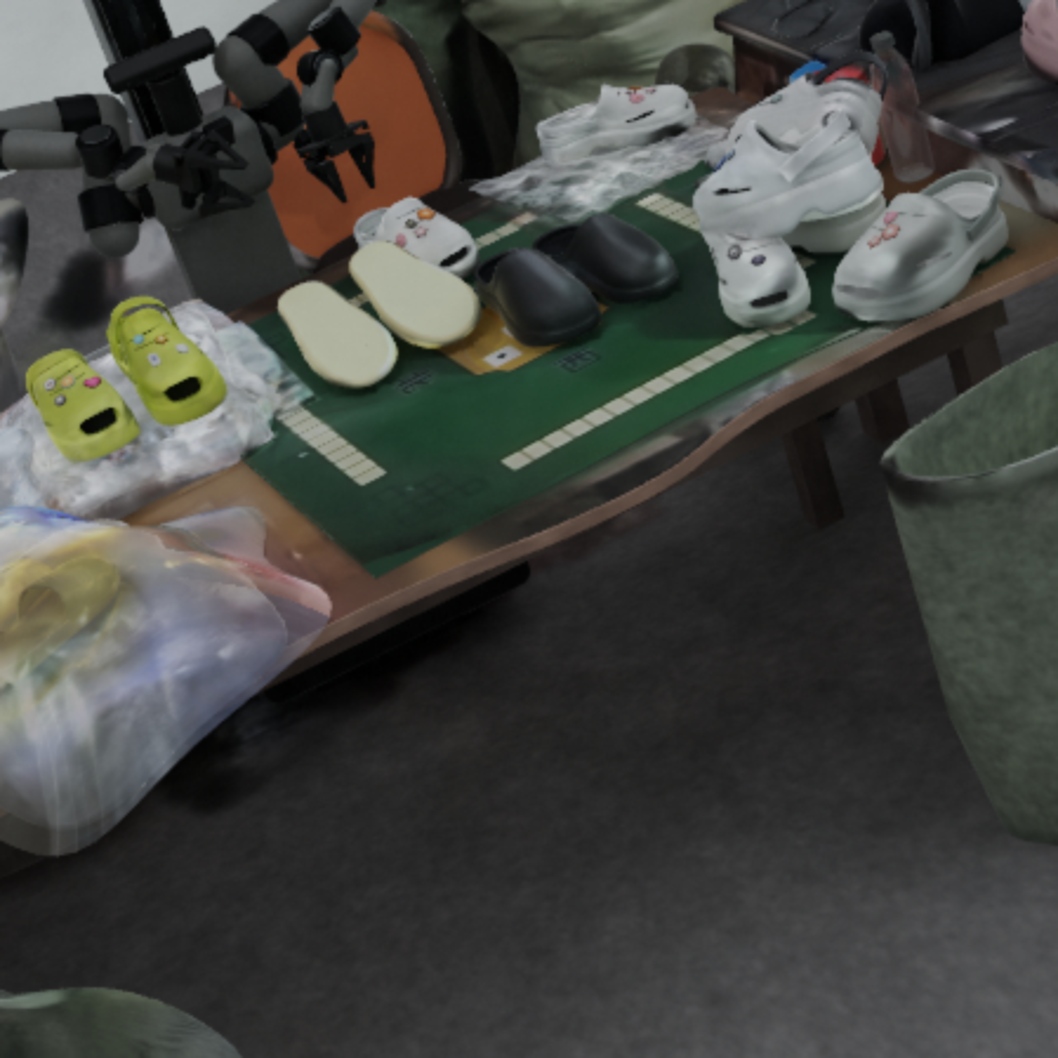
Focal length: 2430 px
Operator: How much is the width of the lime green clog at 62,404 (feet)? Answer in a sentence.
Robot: The physical width of the lime green clog at 62,404 comes out to 0.4 feet.
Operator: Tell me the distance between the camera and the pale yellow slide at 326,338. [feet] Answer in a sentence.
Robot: The pale yellow slide at 326,338 appears at a camera distance of 11.3 feet.
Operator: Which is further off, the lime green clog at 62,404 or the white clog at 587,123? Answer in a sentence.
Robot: Out of the lime green clog at 62,404 and the white clog at 587,123, the one further from the camera is the white clog.
